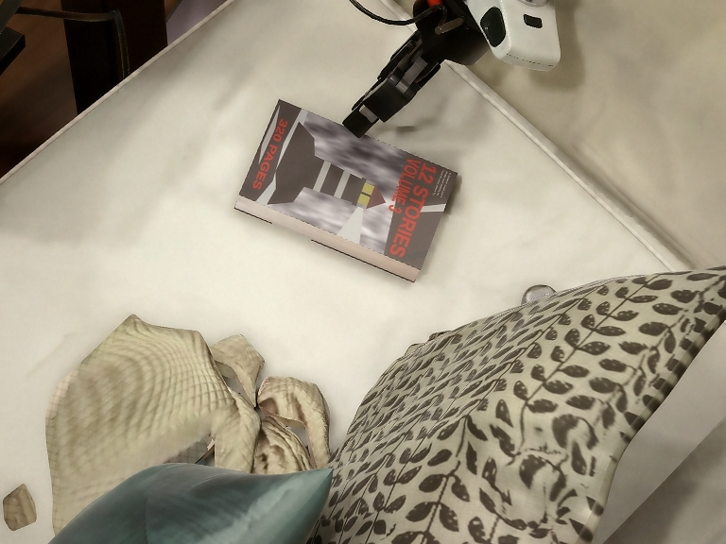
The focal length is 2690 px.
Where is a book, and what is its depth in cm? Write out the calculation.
Position in the image: (323, 194)
Endpoints: (256, 153), (436, 228)
Span in pixels = sqrt((436 - 256)^2 + (228 - 153)^2) = 195 px
Actual span ≈ 17.1 cm
Distance = focal length * actual span / span in pixels = 2690 * 17.1 / 195 = 235.9 cm
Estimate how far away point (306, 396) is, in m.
2.282
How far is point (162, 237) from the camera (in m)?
2.348
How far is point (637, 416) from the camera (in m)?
1.899
